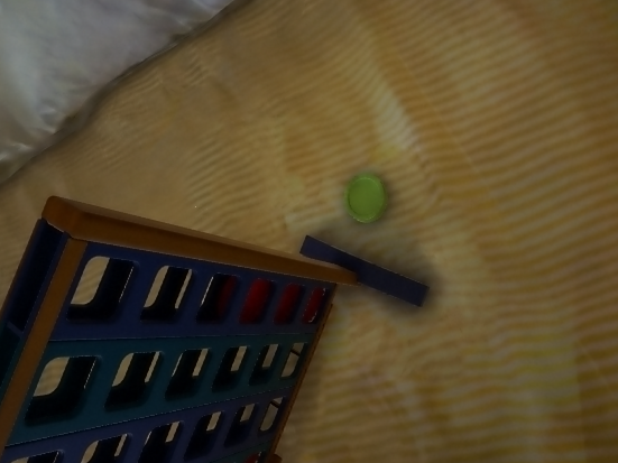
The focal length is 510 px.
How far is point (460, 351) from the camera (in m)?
0.32
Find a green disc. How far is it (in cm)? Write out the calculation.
Location: (358, 197)
Edges: (365, 172), (365, 222)
Size in the image = 222 − 172 = 50 px
Actual size ≈ 3.5 cm
Depth = focal length × actual size ÷ size in the image = 510 × 3.5 ÷ 50 = 35.7 cm
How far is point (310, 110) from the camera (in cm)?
39.2
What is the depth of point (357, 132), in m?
0.37
